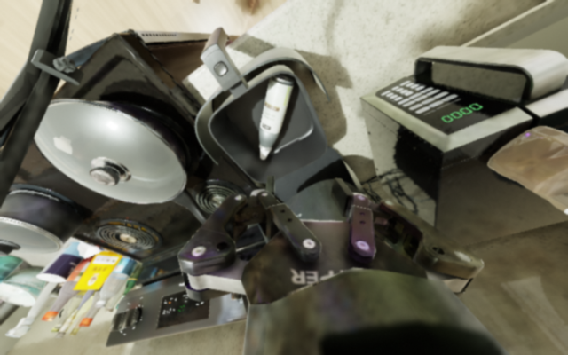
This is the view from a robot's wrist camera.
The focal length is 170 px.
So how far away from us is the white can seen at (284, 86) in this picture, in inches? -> The white can seen at (284, 86) sits about 13.6 in away.
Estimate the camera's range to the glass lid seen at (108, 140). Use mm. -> I'd say 310 mm.
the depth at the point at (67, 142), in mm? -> 306 mm, roughly.
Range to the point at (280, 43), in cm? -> Looks like 35.0 cm.
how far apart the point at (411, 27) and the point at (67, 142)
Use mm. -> I get 707 mm.
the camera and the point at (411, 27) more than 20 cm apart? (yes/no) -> yes
